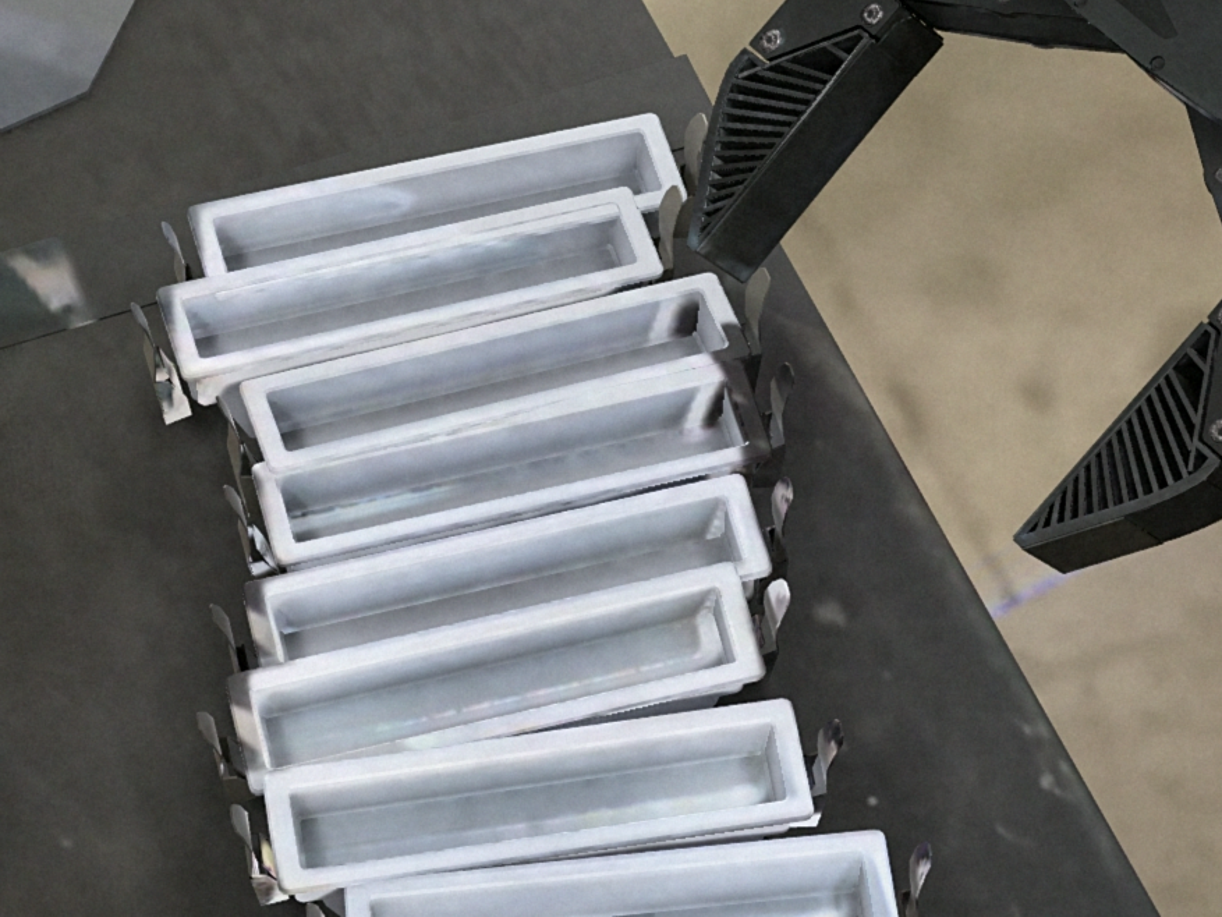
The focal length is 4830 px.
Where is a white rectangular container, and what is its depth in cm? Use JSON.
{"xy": [673, 775], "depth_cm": 124.8}
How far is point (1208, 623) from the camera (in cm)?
249.5
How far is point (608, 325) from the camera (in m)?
1.335
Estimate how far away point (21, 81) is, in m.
1.439
